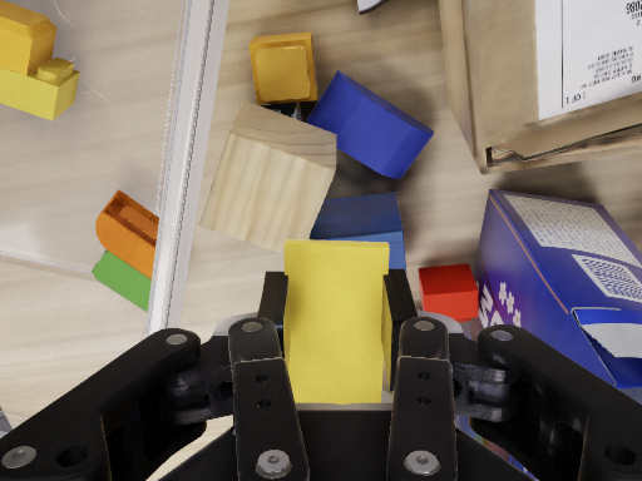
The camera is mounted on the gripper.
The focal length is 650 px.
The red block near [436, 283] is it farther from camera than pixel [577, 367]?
yes
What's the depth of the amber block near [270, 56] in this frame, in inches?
12.9 in or so.
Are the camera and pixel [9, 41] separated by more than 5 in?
yes
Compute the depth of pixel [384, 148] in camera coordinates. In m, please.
It's about 0.350 m away.
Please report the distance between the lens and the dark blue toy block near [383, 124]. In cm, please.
Somewhere near 34.4 cm.
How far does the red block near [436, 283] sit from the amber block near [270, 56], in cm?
That's roughly 16.7 cm.
